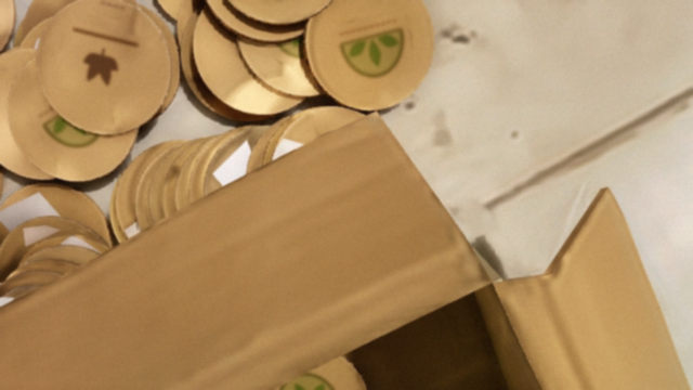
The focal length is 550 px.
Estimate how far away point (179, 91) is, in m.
0.246
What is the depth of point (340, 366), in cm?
25.2
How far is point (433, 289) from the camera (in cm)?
15.0
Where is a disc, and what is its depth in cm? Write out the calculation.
Pixel: (36, 121)
Opposite edges: (8, 94), (116, 167)
Span in the image = sqrt((116 - 8)^2 + (167 - 94)^2) = 130 px
True span ≈ 5.4 cm
Distance = focal length * true span / span in the image = 550 * 5.4 / 130 = 22.8 cm
